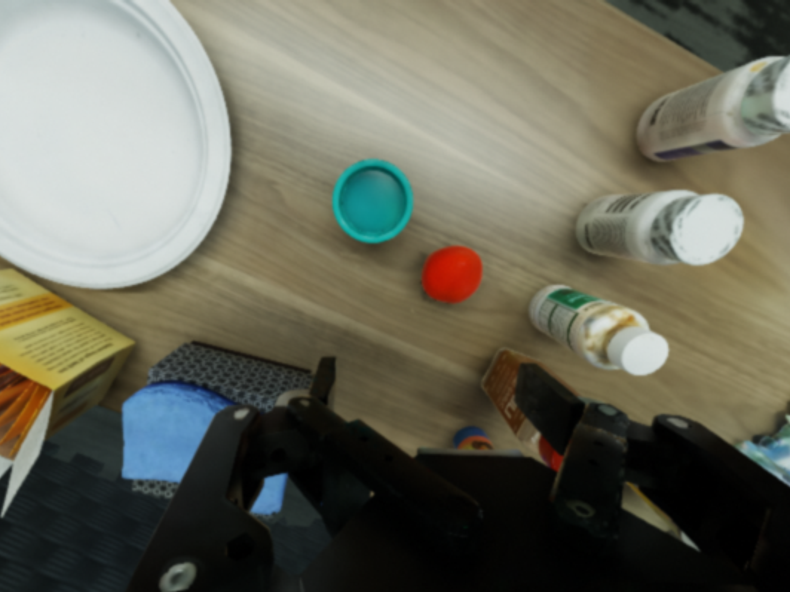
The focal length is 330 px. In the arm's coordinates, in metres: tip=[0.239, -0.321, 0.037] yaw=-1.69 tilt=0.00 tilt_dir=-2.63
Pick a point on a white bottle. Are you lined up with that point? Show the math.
White bottle: pixel (707, 126)
Spot straight below the gripper: (396, 303)
Gap right in the image ≈ 0.174 m
Gap up in the image ≈ 0.132 m
Image right, in the arm's axes = (cos(yaw), sin(yaw)) = (cos(-1.69), sin(-1.69)) = (-0.119, -0.993)
Image up, in the arm's axes = (-sin(yaw), cos(yaw)) = (0.993, -0.119)
Move = gap right × image right + gap up × image up = 0.174 × (-0.119, -0.993) + 0.132 × (0.993, -0.119) = (0.110, -0.188) m
Goal = tip + move = (0.239, -0.321) + (0.110, -0.188) = (0.349, -0.509) m
Distance to move = √(0.110² + (-0.188)²) = 0.218 m
Lined up (within 0.02 m)? 0.218 ≥ 0.02, so no
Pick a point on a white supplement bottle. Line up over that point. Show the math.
White supplement bottle: pixel (614, 214)
Spot straight below the gripper: (396, 303)
Gap right in the image ≈ 0.141 m
Gap up in the image ≈ 0.079 m
Image right, in the arm's axes = (cos(yaw), sin(yaw)) = (cos(-1.69), sin(-1.69)) = (-0.119, -0.993)
Image up, in the arm's axes = (-sin(yaw), cos(yaw)) = (0.993, -0.119)
Move = gap right × image right + gap up × image up = 0.141 × (-0.119, -0.993) + 0.079 × (0.993, -0.119) = (0.062, -0.149) m
Goal = tip + move = (0.239, -0.321) + (0.062, -0.149) = (0.301, -0.470) m
Distance to move = √(0.062² + (-0.149)²) = 0.161 m
Lined up before moving (within 0.02 m)? 0.161 ≥ 0.02, so no
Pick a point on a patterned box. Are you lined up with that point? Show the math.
Patterned box: pixel (273, 379)
Spot straight below the gripper: (396, 303)
Gap right in the image ≈ -0.096 m
Gap up in the image ≈ -0.055 m
Image right, in the arm's axes = (cos(yaw), sin(yaw)) = (cos(-1.69), sin(-1.69)) = (-0.119, -0.993)
Image up, in the arm's axes = (-sin(yaw), cos(yaw)) = (0.993, -0.119)
Move = gap right × image right + gap up × image up = -0.096 × (-0.119, -0.993) + (-0.055) × (0.993, -0.119) = (-0.043, 0.102) m
Goal = tip + move = (0.239, -0.321) + (-0.043, 0.102) = (0.196, -0.219) m
Distance to move = √((-0.043)² + 0.102²) = 0.111 m
Lined up (within 0.02 m)? 0.111 ≥ 0.02, so no
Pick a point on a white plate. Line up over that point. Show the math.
White plate: pixel (118, 174)
Spot straight below the gripper: (396, 303)
Gap right in the image ≈ -0.217 m
Gap up in the image ≈ 0.095 m
Image right, in the arm's axes = (cos(yaw), sin(yaw)) = (cos(-1.69), sin(-1.69)) = (-0.119, -0.993)
Image up, in the arm's axes = (-sin(yaw), cos(yaw)) = (0.993, -0.119)
Move = gap right × image right + gap up × image up = -0.217 × (-0.119, -0.993) + 0.095 × (0.993, -0.119) = (0.120, 0.204) m
Goal = tip + move = (0.239, -0.321) + (0.120, 0.204) = (0.359, -0.117) m
Distance to move = √(0.120² + 0.204²) = 0.237 m
Lined up before moving (within 0.02 m)? 0.237 ≥ 0.02, so no
